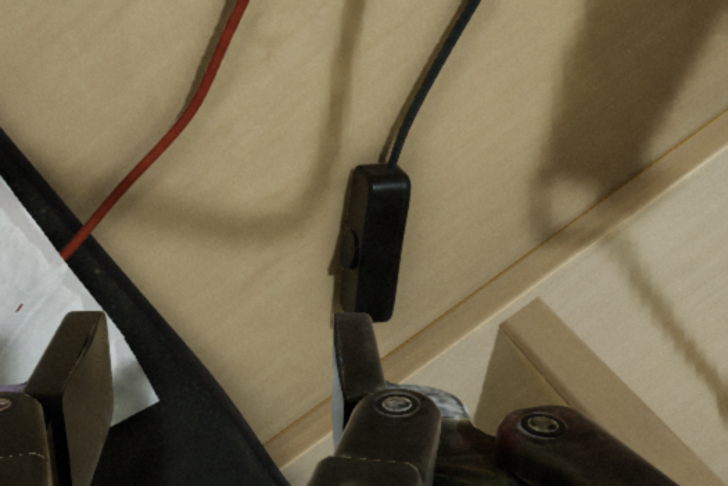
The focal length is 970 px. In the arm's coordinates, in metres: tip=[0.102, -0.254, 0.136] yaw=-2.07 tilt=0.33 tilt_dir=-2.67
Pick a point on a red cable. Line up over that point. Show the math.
Red cable: pixel (201, 92)
Where the gripper would land: (118, 96)
Offset right in the picture: about 0.024 m
Offset up in the picture: about 0.004 m
Picture right, in the arm's axes = (cos(yaw), sin(yaw)) = (cos(-2.07), sin(-2.07)) = (-0.479, -0.878)
Picture up, in the arm's axes = (-sin(yaw), cos(yaw)) = (0.878, -0.479)
Move = offset right * picture right + offset up * picture up = 0.024 * (-0.479, -0.878) + 0.004 * (0.878, -0.479) = (-0.008, -0.023) m
Goal = tip + move = (0.102, -0.254) + (-0.008, -0.023) = (0.094, -0.277) m
Distance to move = sqrt((-0.008)^2 + (-0.023)^2) = 0.024 m
Already lined up (within 0.02 m)? 0.024 >= 0.02, so no
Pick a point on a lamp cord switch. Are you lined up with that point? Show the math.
Lamp cord switch: pixel (368, 195)
Where the gripper would land: (118, 96)
Offset right in the picture: about 0.078 m
Offset up in the picture: about -0.036 m
Picture right, in the arm's axes = (cos(yaw), sin(yaw)) = (cos(-2.07), sin(-2.07)) = (-0.479, -0.878)
Picture up, in the arm's axes = (-sin(yaw), cos(yaw)) = (0.878, -0.479)
Move = offset right * picture right + offset up * picture up = 0.078 * (-0.479, -0.878) + (-0.036) * (0.878, -0.479) = (-0.069, -0.051) m
Goal = tip + move = (0.102, -0.254) + (-0.069, -0.051) = (0.033, -0.305) m
Distance to move = sqrt((-0.069)^2 + (-0.051)^2) = 0.086 m
Lined up (within 0.02 m)? 0.086 >= 0.02, so no
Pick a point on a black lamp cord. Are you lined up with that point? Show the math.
Black lamp cord: pixel (455, 31)
Where the gripper would land: (118, 96)
Offset right in the picture: about 0.110 m
Offset up in the picture: about 0.015 m
Picture right, in the arm's axes = (cos(yaw), sin(yaw)) = (cos(-2.07), sin(-2.07)) = (-0.479, -0.878)
Picture up, in the arm's axes = (-sin(yaw), cos(yaw)) = (0.878, -0.479)
Move = offset right * picture right + offset up * picture up = 0.110 * (-0.479, -0.878) + 0.015 * (0.878, -0.479) = (-0.040, -0.104) m
Goal = tip + move = (0.102, -0.254) + (-0.040, -0.104) = (0.062, -0.358) m
Distance to move = sqrt((-0.040)^2 + (-0.104)^2) = 0.111 m
Lined up (within 0.02 m)? 0.111 >= 0.02, so no
